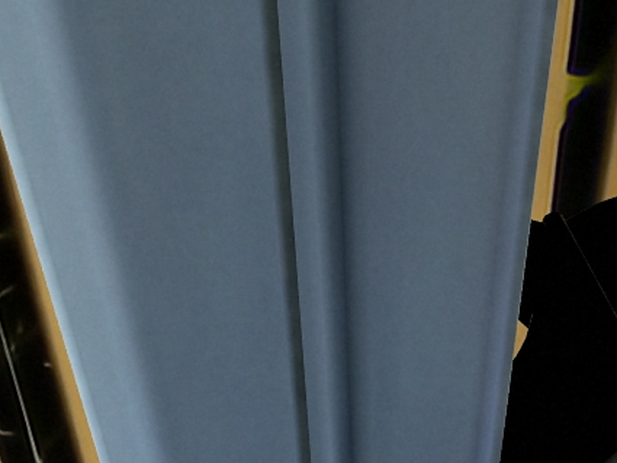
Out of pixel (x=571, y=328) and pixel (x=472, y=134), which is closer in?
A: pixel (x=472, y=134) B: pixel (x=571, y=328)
A

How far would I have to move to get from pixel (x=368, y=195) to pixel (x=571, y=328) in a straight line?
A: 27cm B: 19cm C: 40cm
B

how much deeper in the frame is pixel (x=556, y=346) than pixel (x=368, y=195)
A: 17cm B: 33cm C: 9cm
A

